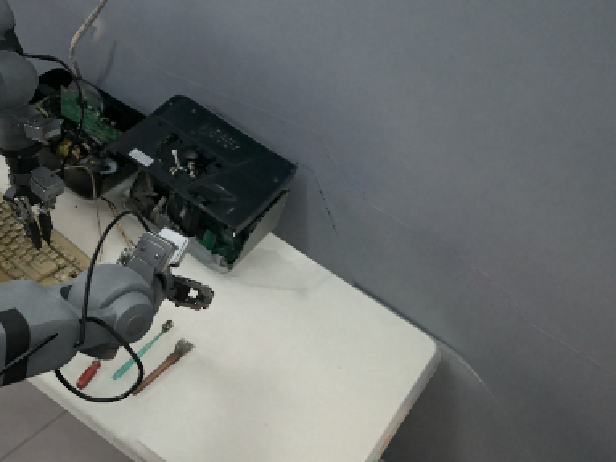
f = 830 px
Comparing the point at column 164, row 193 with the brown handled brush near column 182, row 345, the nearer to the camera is the brown handled brush near column 182, row 345.
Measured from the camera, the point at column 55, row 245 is 1.6 m away.
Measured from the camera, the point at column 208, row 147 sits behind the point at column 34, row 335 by 0.8 m.
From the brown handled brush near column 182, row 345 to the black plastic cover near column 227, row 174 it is 0.3 m.
